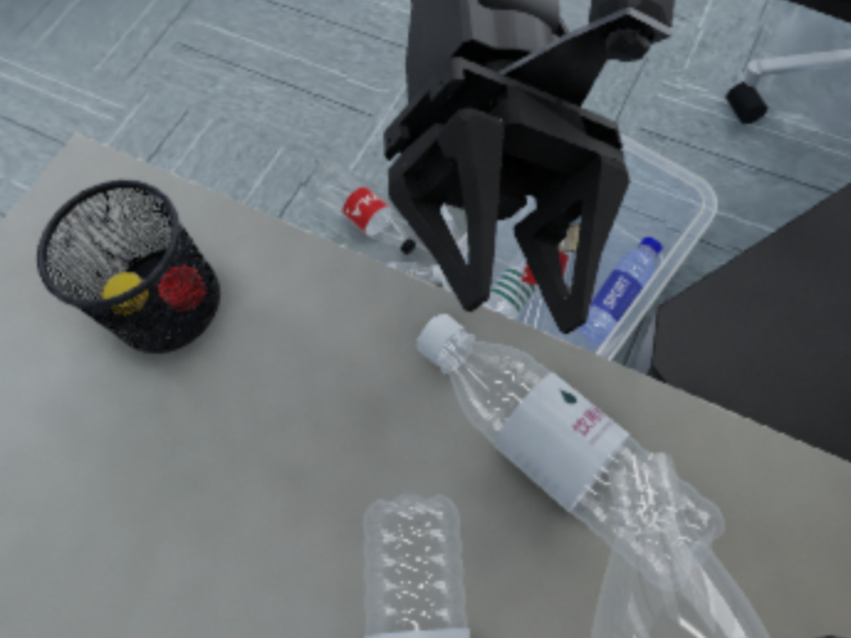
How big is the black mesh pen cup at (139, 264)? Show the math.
True size ≈ 12.8 cm
Edges: (57, 210), (214, 314)
Size in the image = √((214 − 57)² + (314 − 210)²) = 188 px
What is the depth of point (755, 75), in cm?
145.4
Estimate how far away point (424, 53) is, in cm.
39.4
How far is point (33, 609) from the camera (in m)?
0.49
